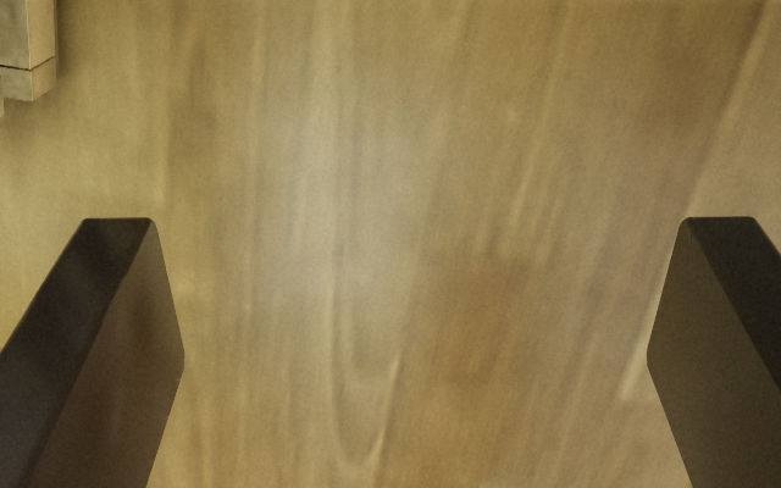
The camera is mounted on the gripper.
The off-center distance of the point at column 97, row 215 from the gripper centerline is 6.5 cm to the left.
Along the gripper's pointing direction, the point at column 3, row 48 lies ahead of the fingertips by 5.6 cm.
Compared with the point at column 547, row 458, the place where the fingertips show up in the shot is higher.
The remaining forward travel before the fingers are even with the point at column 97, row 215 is 6.7 cm.
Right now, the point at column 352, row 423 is 11.0 cm from the gripper tips.
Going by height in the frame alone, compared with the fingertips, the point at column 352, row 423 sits lower.
